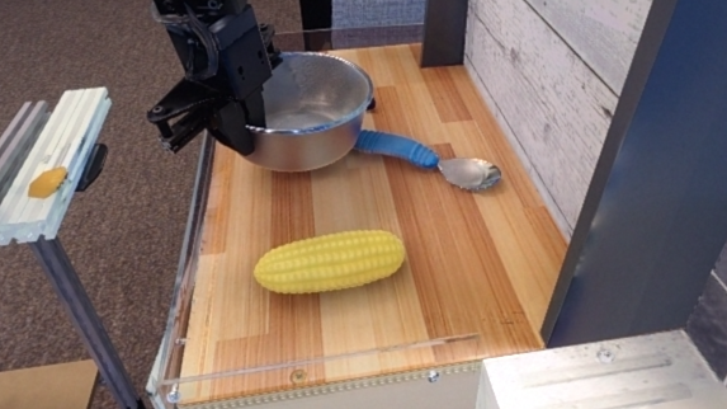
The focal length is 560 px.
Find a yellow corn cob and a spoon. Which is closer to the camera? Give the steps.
Yellow corn cob: at (277, 271), depth ≈ 31.8 cm
Spoon: at (466, 169), depth ≈ 42.8 cm
Comparison: 31.8 < 42.8
Closer to the camera: yellow corn cob
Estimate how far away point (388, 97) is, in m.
0.524
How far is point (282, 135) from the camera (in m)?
0.360
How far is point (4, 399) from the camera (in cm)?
66.3
